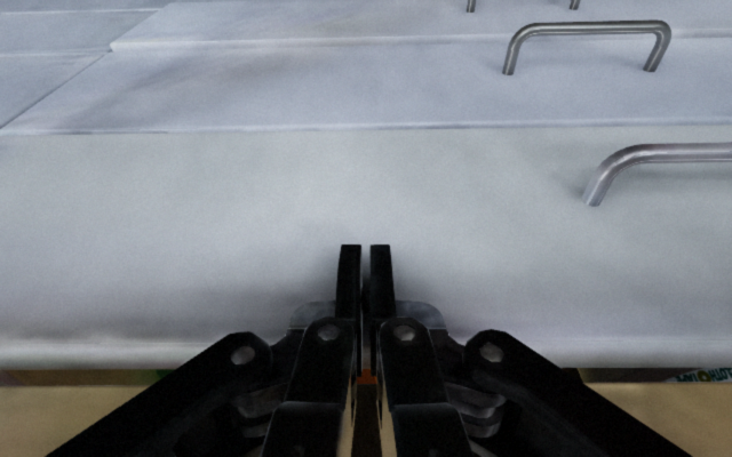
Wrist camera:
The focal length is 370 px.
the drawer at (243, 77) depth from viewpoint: 277 mm
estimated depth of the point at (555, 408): 68 mm
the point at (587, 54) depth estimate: 293 mm
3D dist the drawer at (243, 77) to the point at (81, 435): 263 mm
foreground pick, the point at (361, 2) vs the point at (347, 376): the point at (347, 376)
